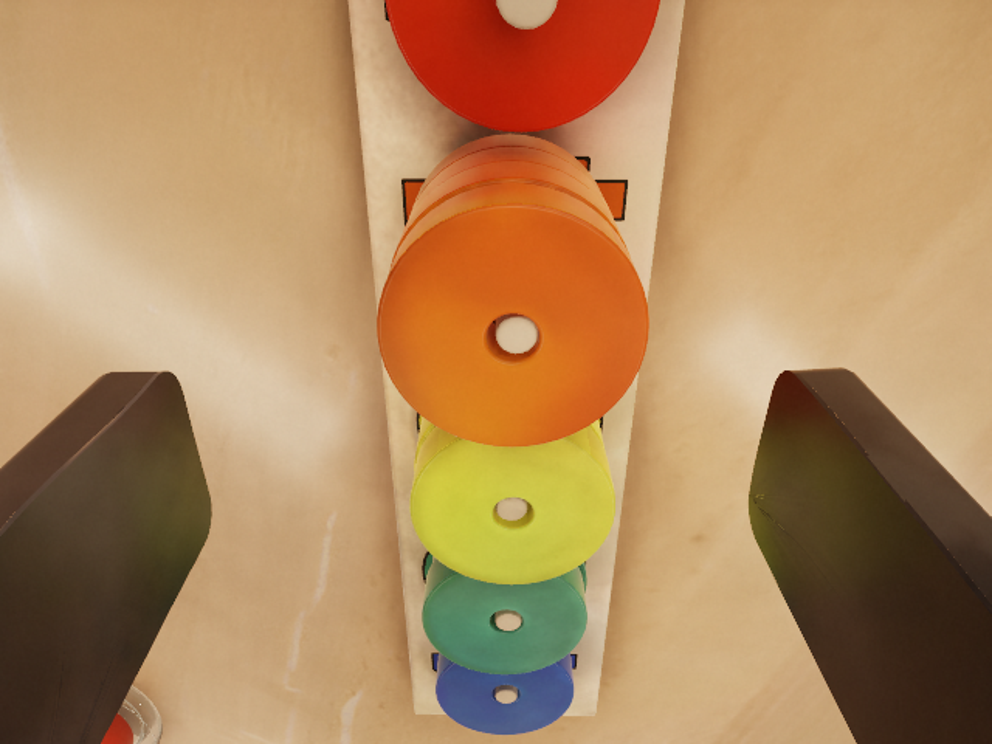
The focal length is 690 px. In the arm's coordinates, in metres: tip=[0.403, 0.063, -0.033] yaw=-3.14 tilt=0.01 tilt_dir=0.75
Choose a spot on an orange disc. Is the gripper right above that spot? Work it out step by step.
Orange disc: at (552, 388)
Spot straight below the gripper: (486, 345)
Offset right in the image: about 0.010 m
Offset up in the image: about -0.006 m
Image right, in the arm's axes = (cos(yaw), sin(yaw)) = (cos(-3.14), sin(-3.14)) = (-1.000, -0.002)
Image up, in the arm's axes = (-sin(yaw), cos(yaw)) = (0.002, -1.000)
Move = offset right * image right + offset up * image up = 0.010 * (-1.000, -0.002) + (-0.006) * (0.002, -1.000) = (-0.010, 0.006) m
Target = tip + move = (0.403, 0.063) + (-0.010, 0.006) = (0.393, 0.069) m
Distance to move = sqrt((-0.010)^2 + 0.006^2) = 0.012 m
Lined up (within 0.02 m)? 0.012 < 0.02, so yes
